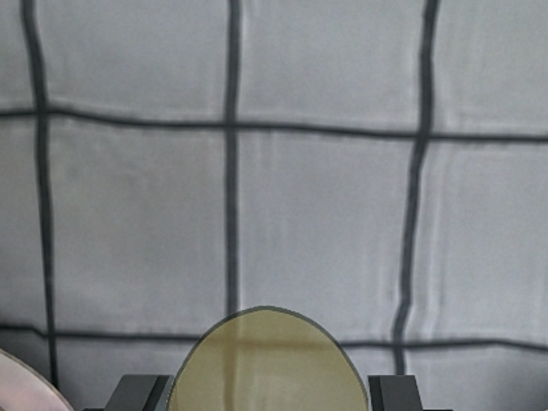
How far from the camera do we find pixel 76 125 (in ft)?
0.56

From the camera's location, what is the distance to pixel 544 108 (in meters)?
0.17

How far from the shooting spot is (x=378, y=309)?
18.1 cm

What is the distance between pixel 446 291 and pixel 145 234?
0.216 feet

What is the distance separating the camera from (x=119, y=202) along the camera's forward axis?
0.18m

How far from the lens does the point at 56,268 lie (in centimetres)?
18.1

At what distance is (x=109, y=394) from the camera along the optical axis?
0.615ft

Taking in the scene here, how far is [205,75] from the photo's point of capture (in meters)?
0.17

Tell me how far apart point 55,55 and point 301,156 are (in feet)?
0.17

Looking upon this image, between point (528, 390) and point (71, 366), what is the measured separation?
0.341 feet

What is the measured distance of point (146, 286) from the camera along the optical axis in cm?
18.1

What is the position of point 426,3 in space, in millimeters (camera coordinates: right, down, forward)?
(30, -40, 164)

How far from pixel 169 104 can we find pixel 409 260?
0.196 ft

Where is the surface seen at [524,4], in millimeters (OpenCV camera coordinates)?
(50, -40, 165)

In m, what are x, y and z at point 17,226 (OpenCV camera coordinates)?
(-0.053, 0.005, 0.178)

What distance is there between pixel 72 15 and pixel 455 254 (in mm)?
91

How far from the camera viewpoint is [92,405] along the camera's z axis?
189 mm

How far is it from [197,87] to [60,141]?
1.19 inches
